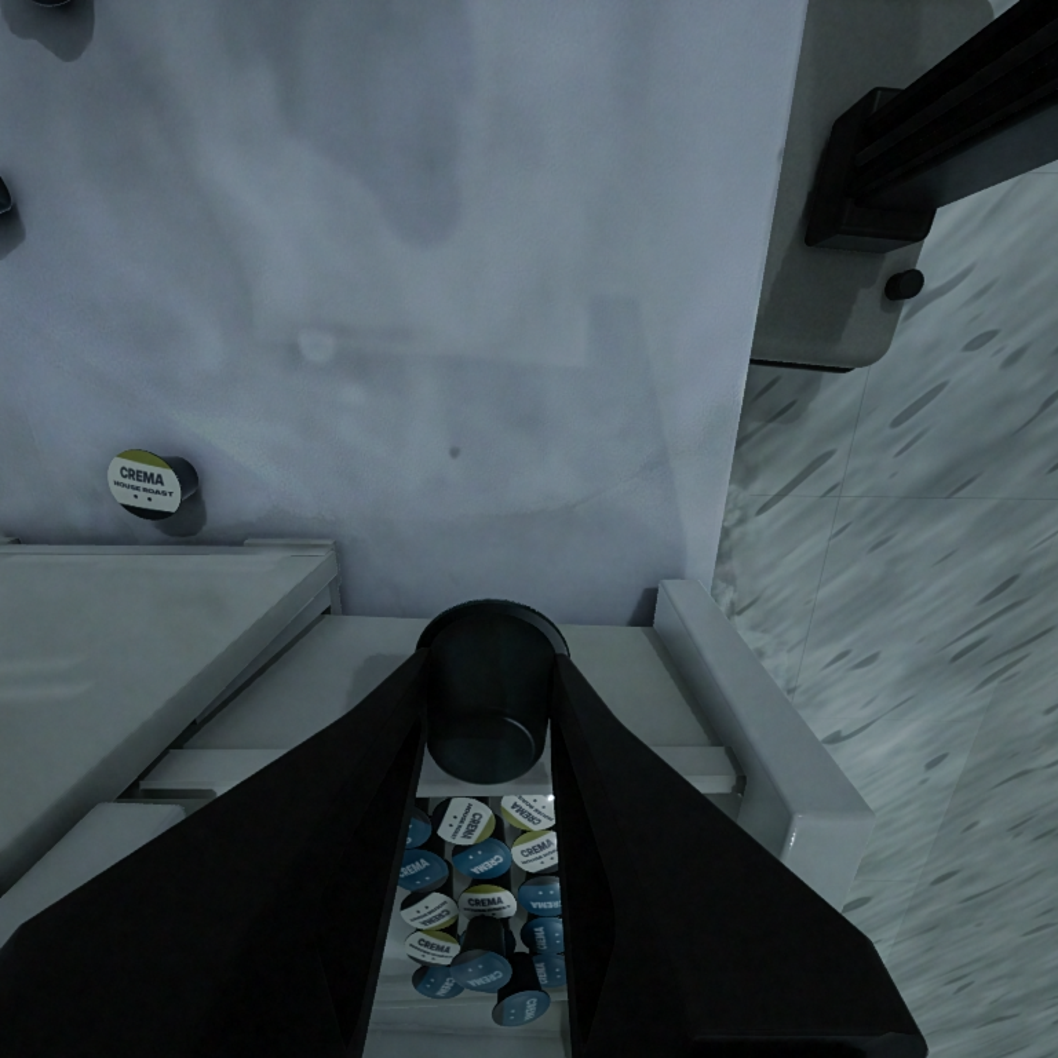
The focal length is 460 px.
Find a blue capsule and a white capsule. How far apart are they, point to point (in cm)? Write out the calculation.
Blue capsule: at (478, 857), depth ≈ 29.6 cm
White capsule: at (471, 901), depth ≈ 30.4 cm
Offset in the image plane ≈ 3.5 cm
Depth offset = 30.4 - 29.6 = 0.8 cm
Total distance = sqrt(offset in the image plane^2 + depth offset^2) = sqrt(3.5^2 + 0.8^2) = 3.6 cm
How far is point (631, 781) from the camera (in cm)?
6.2
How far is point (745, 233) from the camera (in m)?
0.23
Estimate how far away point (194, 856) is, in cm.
4.6
